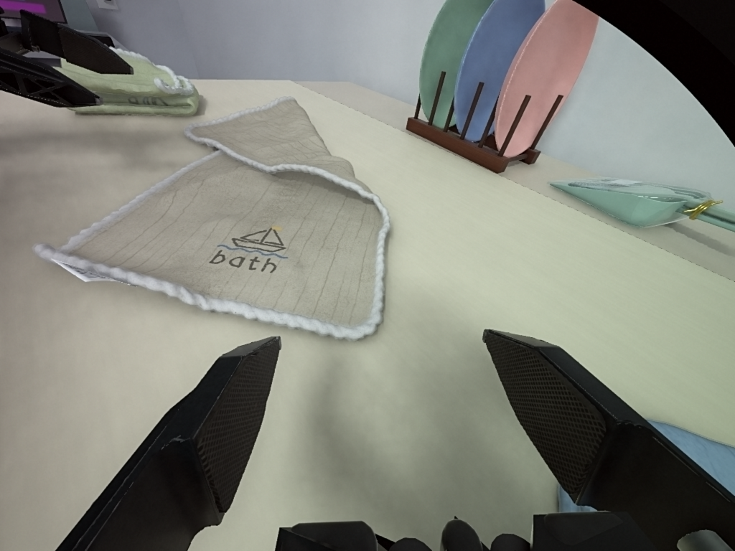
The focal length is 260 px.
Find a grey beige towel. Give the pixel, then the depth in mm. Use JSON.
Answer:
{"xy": [289, 196], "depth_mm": 262}

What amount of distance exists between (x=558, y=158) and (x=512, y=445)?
57.7 cm

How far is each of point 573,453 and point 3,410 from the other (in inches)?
8.67

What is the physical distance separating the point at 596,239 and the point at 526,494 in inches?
11.49

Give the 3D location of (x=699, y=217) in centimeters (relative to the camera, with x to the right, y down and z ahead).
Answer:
(39.3, -6.9, 30.4)

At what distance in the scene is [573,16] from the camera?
1.112 ft

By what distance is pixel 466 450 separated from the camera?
0.416 ft

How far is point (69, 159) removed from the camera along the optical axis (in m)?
0.27

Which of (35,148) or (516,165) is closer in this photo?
(35,148)

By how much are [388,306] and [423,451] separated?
0.289 feet

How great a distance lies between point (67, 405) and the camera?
0.391 ft

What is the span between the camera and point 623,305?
218mm

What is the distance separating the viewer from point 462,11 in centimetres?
41.1

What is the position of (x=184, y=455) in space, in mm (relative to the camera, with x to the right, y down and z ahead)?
(-37, 36, 52)

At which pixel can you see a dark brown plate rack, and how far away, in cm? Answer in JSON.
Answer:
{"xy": [466, 152], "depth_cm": 42.8}

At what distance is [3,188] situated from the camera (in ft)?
0.74

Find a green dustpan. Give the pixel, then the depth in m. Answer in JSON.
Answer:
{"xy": [629, 206], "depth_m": 0.319}

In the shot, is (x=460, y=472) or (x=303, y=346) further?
(x=303, y=346)

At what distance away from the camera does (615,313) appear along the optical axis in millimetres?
210

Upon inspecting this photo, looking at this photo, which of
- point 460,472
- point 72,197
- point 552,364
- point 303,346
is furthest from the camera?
point 72,197
